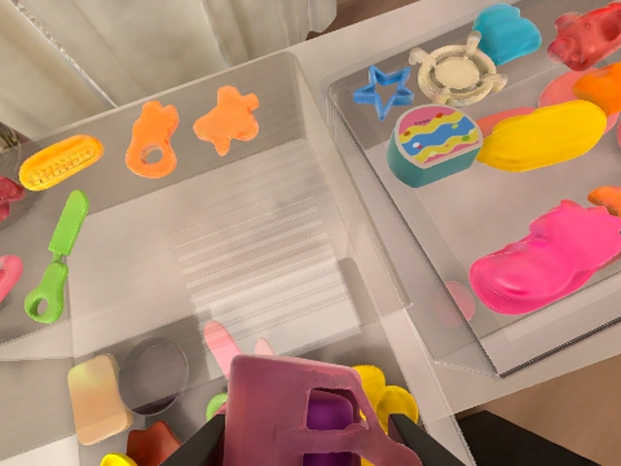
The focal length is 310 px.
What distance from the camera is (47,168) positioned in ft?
0.80

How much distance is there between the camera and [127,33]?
635 mm

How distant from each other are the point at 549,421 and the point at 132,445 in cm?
98.1

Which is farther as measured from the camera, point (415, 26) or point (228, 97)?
point (415, 26)

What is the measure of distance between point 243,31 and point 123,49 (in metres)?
0.30

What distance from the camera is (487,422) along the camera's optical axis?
0.75 m

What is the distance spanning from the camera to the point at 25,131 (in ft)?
2.05

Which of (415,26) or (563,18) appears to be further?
(415,26)

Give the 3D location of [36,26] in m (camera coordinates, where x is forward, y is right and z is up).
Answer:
(0.558, -0.501, 0.377)

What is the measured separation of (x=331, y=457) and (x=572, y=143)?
0.23m

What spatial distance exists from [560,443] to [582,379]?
0.17m

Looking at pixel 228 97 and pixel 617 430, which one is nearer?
pixel 228 97

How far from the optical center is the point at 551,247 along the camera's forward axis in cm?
17.9

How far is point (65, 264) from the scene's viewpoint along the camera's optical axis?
217 millimetres

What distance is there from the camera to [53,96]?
1.948 feet

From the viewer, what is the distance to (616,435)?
79.0 cm

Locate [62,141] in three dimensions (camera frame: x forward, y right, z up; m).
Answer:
(0.249, -0.202, 0.074)
